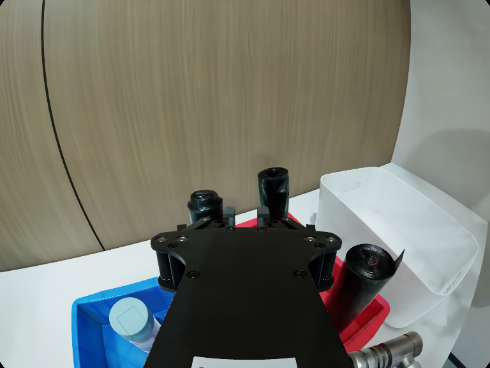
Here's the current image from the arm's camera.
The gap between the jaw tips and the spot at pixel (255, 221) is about 18.1 cm.
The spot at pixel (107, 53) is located 29.6 cm from the end effector's fingertips.
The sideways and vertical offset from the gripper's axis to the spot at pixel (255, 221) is 1.6 cm right and 6.5 cm down.
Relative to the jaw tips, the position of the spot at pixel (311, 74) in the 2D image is higher.
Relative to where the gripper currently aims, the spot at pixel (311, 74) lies 13.7 cm right and 21.3 cm up.
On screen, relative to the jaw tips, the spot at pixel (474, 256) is lower.
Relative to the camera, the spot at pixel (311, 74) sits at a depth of 38.1 cm.
